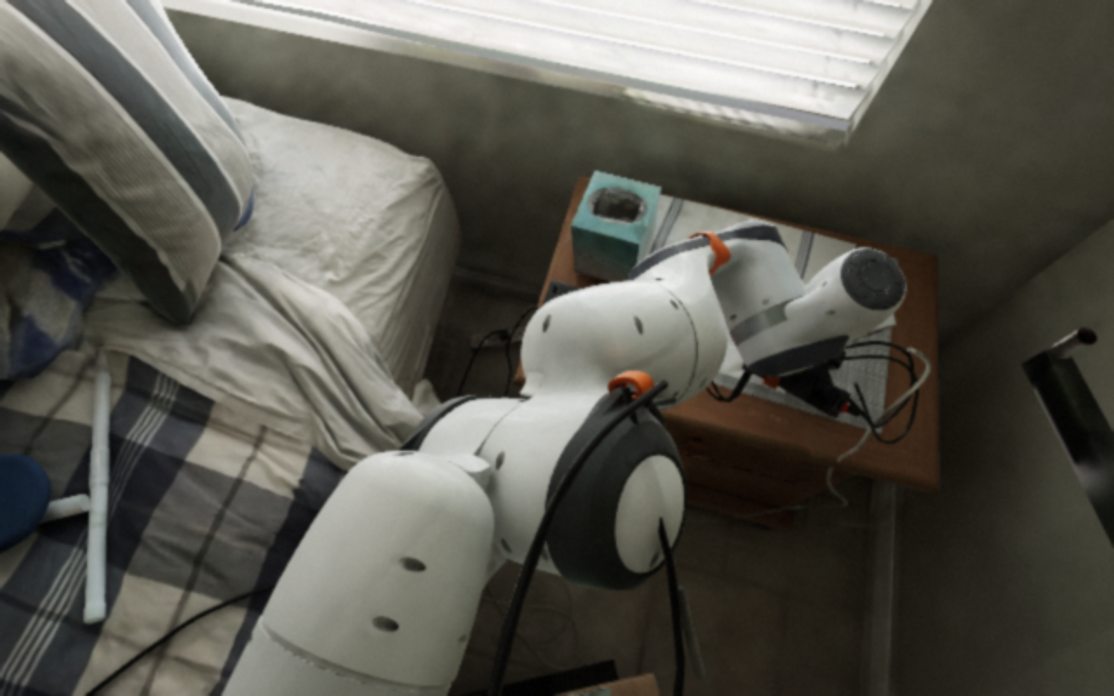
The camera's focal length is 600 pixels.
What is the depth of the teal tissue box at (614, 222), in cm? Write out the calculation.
Real size ≈ 16.9 cm
Edge pixels: (600, 279), (626, 177)
Apparent size = √((626 − 600)² + (279 − 177)²) = 105 px
Depth = focal length × real size ÷ apparent size = 600 × 16.9 ÷ 105 = 96.6 cm
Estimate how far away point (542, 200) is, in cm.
132.2
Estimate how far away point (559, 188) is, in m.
1.27
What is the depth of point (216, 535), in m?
0.81
